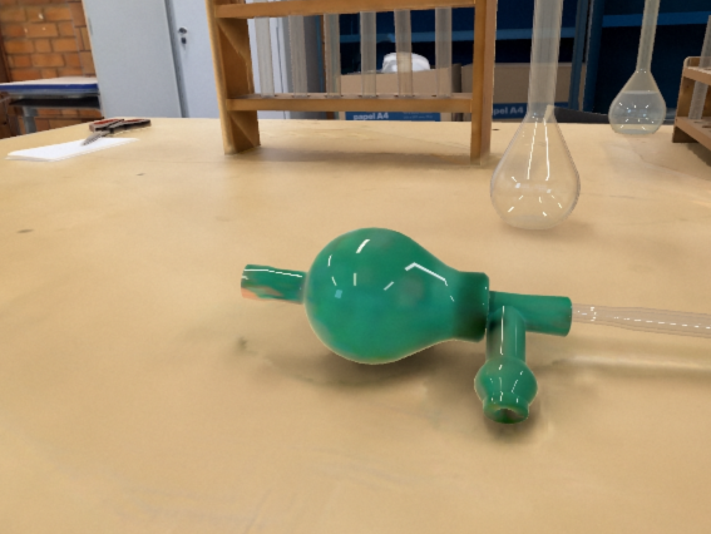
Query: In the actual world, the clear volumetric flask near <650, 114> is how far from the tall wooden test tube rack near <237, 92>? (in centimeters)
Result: 46.0 centimeters.
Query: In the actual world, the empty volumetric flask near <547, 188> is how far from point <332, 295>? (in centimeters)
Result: 19.3 centimeters.
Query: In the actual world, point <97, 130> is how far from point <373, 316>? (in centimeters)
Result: 74.9 centimeters.
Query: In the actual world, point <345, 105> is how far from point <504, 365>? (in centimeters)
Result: 42.8 centimeters.
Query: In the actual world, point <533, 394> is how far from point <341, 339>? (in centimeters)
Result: 6.6 centimeters.
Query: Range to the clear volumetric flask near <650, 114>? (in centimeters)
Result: 62.5 centimeters.
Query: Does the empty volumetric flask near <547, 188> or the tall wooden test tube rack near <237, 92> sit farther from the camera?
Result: The tall wooden test tube rack.
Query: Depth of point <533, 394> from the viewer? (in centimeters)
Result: 18.0 centimeters.
